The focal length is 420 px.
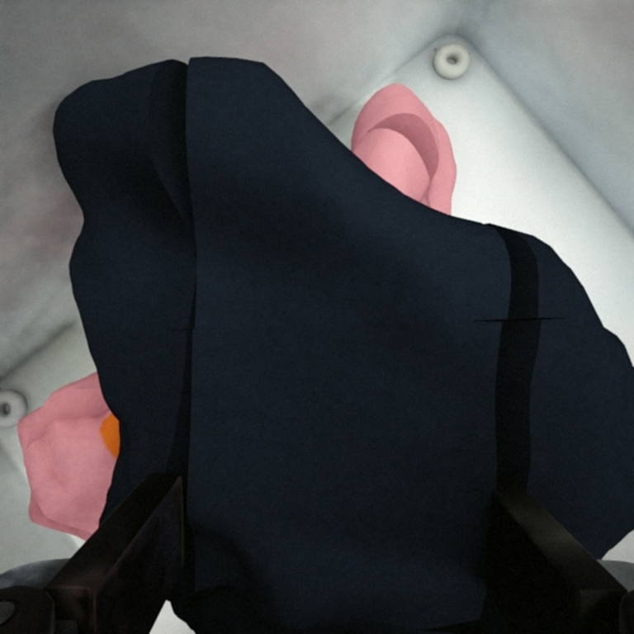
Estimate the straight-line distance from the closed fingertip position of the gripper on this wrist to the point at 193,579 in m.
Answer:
0.039

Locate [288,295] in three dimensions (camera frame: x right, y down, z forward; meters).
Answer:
(-0.006, -0.005, 0.093)

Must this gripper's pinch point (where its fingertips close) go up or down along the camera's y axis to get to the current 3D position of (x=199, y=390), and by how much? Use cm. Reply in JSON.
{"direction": "up", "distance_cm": 2.7}

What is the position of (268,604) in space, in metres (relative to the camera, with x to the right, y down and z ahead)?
(-0.010, 0.058, 0.084)

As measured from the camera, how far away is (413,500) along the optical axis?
0.276ft

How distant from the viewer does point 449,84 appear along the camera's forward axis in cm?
24.6

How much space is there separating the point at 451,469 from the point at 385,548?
2.1 cm

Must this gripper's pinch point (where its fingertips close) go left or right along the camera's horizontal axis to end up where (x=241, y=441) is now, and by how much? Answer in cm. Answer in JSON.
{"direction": "left", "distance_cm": 1.9}

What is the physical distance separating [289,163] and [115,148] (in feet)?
0.135

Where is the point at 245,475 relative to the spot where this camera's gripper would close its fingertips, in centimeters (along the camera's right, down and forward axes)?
(-1.7, -1.1, -1.0)

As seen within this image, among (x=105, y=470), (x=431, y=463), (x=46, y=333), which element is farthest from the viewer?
(x=46, y=333)

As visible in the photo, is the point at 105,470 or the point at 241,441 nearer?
the point at 241,441

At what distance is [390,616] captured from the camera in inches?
3.39

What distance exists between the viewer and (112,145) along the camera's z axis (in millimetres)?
92

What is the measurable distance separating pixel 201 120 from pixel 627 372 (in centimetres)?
11.3

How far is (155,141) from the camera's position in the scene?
9.0 cm

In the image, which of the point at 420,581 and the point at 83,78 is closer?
the point at 420,581

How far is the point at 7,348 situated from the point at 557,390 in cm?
24.4

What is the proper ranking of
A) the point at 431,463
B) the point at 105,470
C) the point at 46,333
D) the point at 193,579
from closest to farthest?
1. the point at 431,463
2. the point at 193,579
3. the point at 105,470
4. the point at 46,333

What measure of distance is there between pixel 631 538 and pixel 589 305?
19.1cm

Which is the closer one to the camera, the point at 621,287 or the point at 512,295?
the point at 512,295

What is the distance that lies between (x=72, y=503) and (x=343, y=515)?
0.113 metres

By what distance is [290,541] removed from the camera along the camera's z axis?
8.4cm

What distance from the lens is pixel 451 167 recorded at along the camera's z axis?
7.54 inches

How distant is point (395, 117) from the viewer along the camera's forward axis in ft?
0.502

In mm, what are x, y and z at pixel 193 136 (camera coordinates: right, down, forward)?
(-25, -37, 86)

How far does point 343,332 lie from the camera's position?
3.42 inches
